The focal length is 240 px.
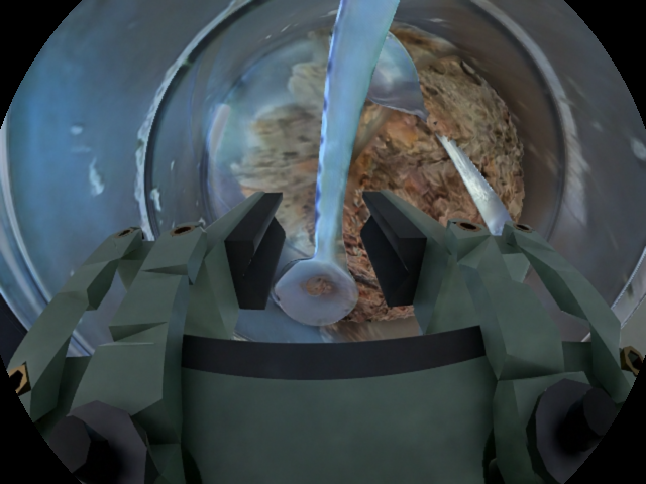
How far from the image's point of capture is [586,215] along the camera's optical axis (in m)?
0.069

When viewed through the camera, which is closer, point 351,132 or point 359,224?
point 351,132

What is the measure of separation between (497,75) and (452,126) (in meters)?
0.047

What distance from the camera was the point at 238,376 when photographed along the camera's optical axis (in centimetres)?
2.0

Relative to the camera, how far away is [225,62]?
0.267 ft

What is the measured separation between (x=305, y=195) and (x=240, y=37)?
105 millimetres

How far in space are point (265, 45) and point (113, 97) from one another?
89mm

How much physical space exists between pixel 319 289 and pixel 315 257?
5.7cm

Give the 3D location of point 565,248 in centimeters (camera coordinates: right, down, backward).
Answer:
(15.0, 0.4, -9.0)

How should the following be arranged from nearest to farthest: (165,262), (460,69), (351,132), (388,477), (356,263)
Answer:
1. (388,477)
2. (165,262)
3. (351,132)
4. (460,69)
5. (356,263)

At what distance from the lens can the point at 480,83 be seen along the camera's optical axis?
0.093 meters

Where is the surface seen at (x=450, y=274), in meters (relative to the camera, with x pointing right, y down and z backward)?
(0.027, 0.007, -0.045)

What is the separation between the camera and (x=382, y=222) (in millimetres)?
69

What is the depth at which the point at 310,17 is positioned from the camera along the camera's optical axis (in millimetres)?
78

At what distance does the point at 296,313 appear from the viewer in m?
0.197

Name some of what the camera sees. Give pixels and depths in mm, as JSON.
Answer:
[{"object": "light blue spoon", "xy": [325, 291], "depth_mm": 196}]

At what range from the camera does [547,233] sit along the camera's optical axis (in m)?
0.106

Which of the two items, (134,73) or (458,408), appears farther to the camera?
(134,73)
